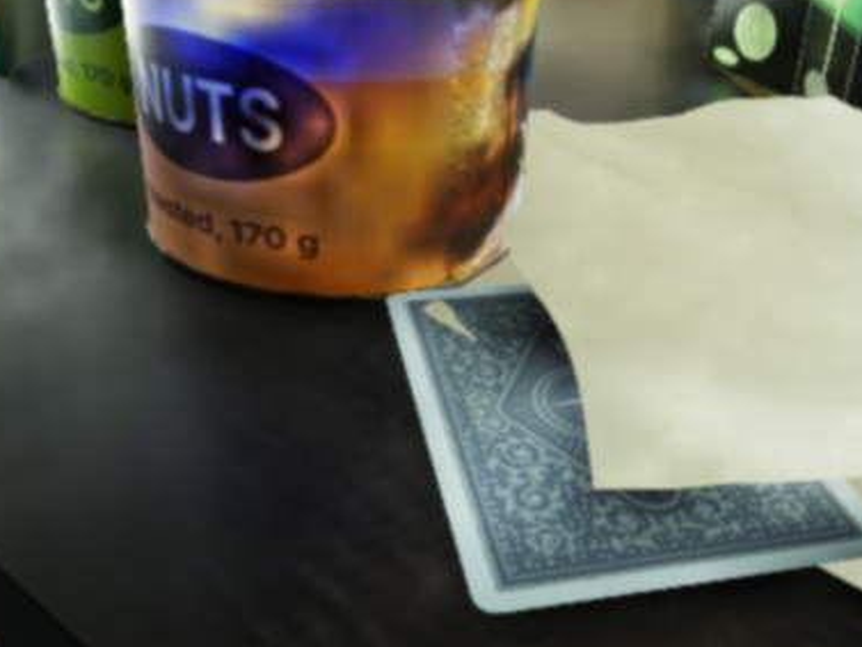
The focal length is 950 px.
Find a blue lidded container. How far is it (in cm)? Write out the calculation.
Location: (254, 186)
Opposite edges: (139, 127), (525, 135)
Span in pixels = sqrt((525 - 139)**2 + (135 - 127)**2) = 386 px
Physical span ~ 7.7 cm
Distance from the camera = focal length * physical span / span in pixels = 950 * 7.7 / 386 = 19.0 cm
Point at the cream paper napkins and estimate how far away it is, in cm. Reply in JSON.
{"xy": [826, 211], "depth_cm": 23.5}
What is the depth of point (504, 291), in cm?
19.5
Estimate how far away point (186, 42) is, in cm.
16.8
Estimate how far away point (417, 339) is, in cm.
17.7
